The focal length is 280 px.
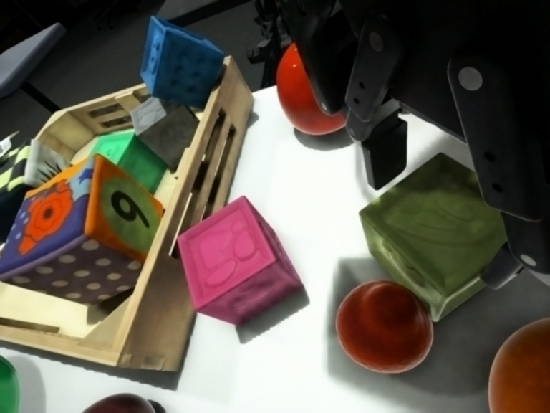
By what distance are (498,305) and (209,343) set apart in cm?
17.6

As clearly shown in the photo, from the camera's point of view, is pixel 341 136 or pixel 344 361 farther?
pixel 341 136

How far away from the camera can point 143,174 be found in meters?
0.286

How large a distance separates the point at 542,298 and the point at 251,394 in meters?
0.167

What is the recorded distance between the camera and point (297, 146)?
10.28 inches

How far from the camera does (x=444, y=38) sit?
0.060 metres

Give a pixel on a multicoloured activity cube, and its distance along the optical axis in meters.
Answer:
(109,222), 0.196 meters

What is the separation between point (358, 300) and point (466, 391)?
2.67 inches

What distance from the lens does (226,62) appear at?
0.925ft

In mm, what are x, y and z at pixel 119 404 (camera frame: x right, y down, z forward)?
(-90, 115, 161)

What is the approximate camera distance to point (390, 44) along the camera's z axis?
6.5cm

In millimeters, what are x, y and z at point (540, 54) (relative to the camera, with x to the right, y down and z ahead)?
(44, -25, 46)

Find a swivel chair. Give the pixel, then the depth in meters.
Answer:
[36, 51], 1.235 meters

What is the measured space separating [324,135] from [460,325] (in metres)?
0.176

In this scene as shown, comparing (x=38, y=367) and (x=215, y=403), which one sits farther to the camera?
(x=38, y=367)

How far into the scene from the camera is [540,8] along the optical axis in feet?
0.139

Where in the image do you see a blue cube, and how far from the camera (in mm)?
[167, 63], 238 mm

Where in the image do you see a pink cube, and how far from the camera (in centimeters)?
[222,253], 16.7 centimeters

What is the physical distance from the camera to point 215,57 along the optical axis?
25.3cm

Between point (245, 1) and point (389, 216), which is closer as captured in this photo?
point (389, 216)

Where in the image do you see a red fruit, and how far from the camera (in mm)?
[365,328], 125 mm

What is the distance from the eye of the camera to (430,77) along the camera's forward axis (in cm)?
6.9
